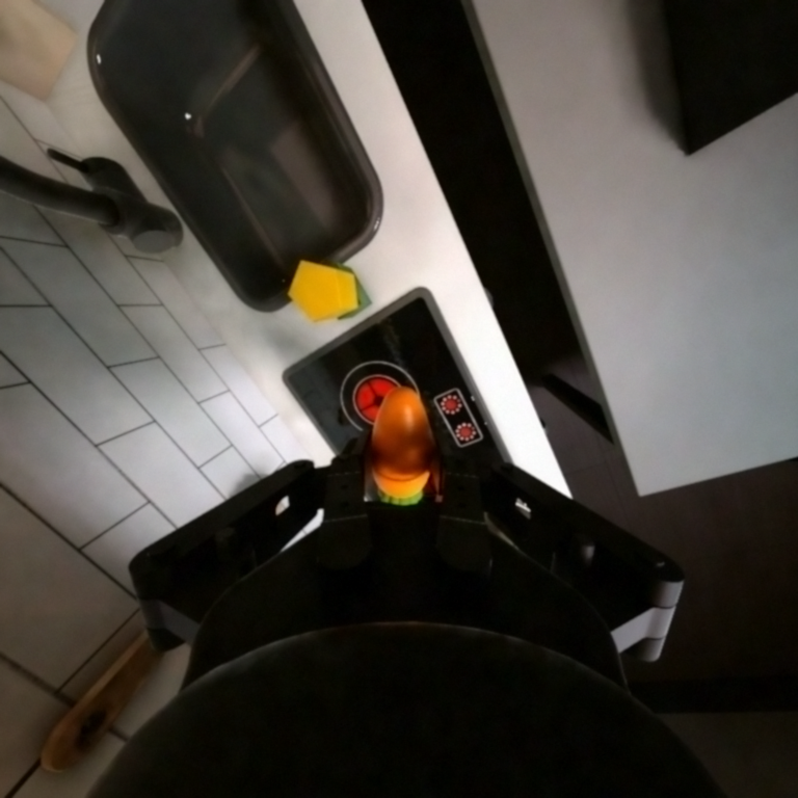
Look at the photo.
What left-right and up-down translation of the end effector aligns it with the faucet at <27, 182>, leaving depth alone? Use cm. left 23.9 cm, up 16.3 cm
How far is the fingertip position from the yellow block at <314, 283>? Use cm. 12.7 cm
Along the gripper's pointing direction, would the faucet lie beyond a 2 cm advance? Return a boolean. true
